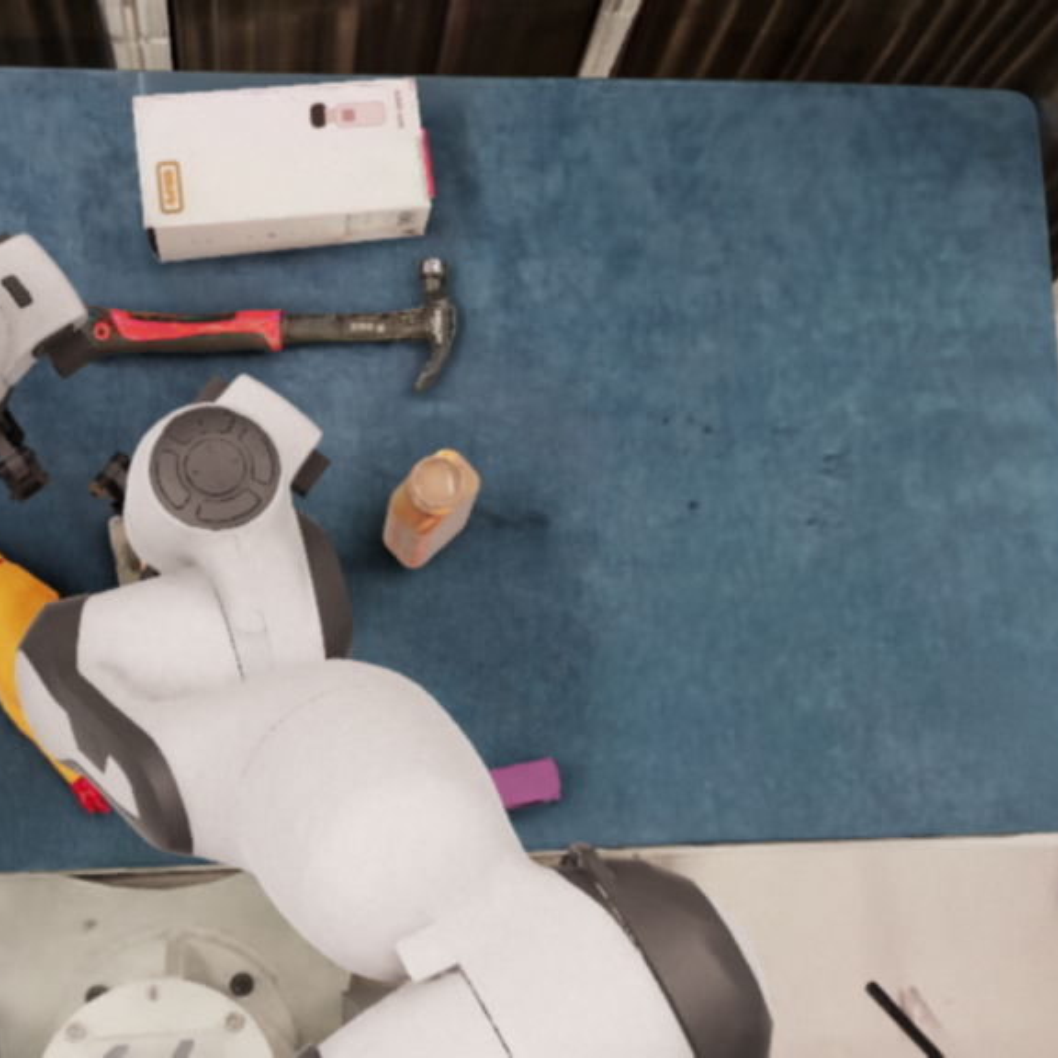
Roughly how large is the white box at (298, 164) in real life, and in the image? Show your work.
Physical span ≈ 21.0 cm
Edge pixels: (139, 180), (429, 152)
Span in pixels = sqrt((429 - 139)^2 + (180 - 152)^2) = 291 px
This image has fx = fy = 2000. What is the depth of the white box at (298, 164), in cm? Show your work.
Depth = focal length * physical span / span in pixels = 2000 * 21.0 / 291 = 144.3 cm
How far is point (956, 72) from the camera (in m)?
1.706
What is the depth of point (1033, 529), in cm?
159.4
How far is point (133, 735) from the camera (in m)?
0.942
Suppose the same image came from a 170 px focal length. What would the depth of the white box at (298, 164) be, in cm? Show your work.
Depth = focal length * physical span / span in pixels = 170 * 21.0 / 291 = 12.3 cm
